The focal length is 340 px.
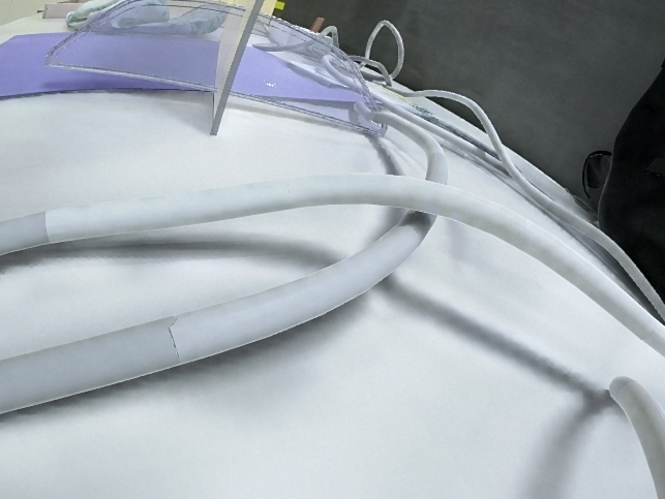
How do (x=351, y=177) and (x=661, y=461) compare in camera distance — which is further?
(x=351, y=177)

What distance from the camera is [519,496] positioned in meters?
0.050

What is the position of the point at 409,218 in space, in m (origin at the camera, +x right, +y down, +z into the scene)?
(0.018, -0.007, 0.080)

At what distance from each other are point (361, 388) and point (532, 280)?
102mm

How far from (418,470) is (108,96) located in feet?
0.631

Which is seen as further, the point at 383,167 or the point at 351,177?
the point at 383,167

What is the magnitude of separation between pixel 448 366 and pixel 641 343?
0.470 feet

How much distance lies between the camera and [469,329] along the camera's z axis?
3.47 inches

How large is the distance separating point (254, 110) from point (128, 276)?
0.459 feet

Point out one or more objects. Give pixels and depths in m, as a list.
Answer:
- clear screen [327,82]: 0.174 m
- light grey cable [49,366]: 0.033 m

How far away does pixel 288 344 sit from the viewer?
66 mm

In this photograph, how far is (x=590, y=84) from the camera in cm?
36.5

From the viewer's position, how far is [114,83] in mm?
146

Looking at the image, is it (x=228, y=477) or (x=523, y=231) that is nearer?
(x=228, y=477)

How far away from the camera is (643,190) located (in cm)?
21.3

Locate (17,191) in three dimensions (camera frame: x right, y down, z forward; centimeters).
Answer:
(-8.9, -1.6, 6.7)

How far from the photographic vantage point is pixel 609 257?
0.219m

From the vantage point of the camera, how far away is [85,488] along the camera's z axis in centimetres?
3.1
